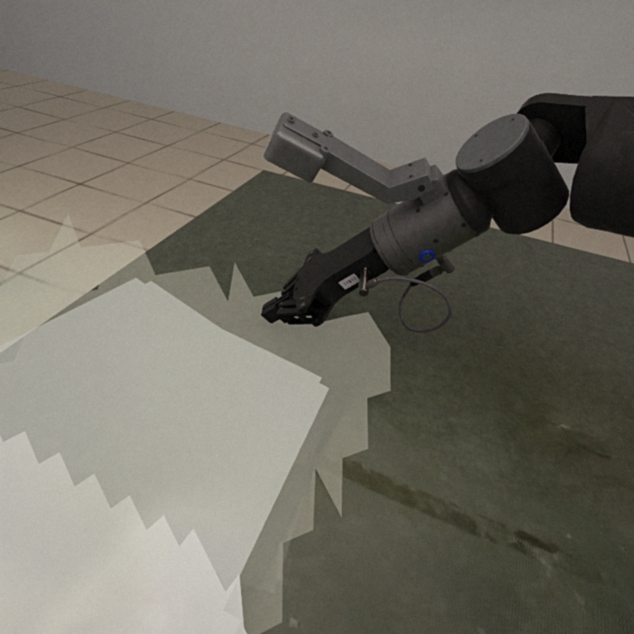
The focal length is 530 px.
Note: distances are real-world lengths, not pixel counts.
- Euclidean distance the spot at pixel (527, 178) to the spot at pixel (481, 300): 265mm
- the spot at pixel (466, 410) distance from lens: 473mm
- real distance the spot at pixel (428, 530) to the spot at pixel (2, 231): 2076mm
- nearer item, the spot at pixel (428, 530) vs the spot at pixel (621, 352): The spot at pixel (428, 530)
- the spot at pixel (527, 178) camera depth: 384mm
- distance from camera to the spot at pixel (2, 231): 1961mm
